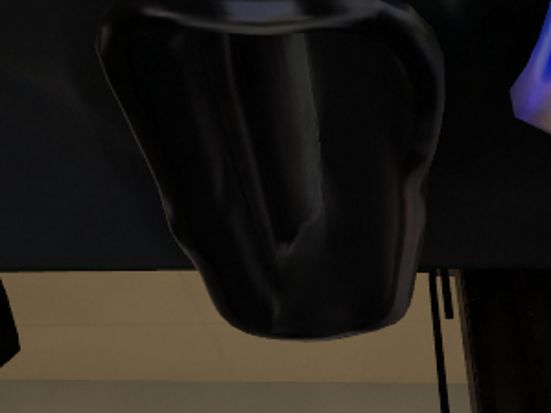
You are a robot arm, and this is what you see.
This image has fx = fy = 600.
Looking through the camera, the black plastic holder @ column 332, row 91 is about 12.7 cm away.
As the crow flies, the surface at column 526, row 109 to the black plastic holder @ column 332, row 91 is 4.2 cm.
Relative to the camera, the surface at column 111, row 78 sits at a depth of 9.7 cm.
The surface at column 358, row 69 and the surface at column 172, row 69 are 3.7 cm apart.
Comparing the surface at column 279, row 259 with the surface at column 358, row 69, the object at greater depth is the surface at column 279, row 259.
